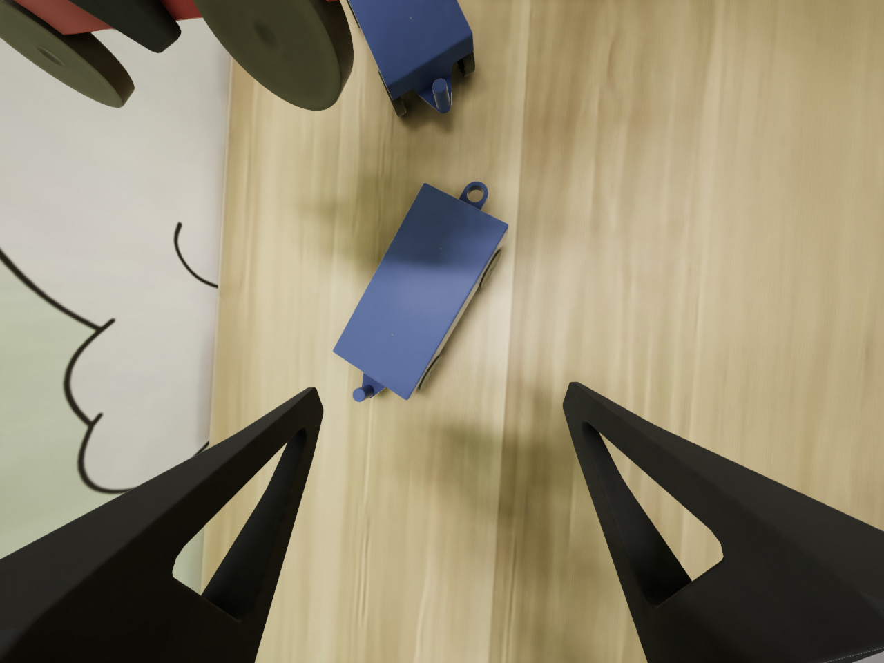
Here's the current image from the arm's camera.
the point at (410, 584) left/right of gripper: left
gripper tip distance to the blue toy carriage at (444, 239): 0.131 m
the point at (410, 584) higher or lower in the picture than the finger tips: lower
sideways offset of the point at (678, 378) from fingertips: right by 0.184 m
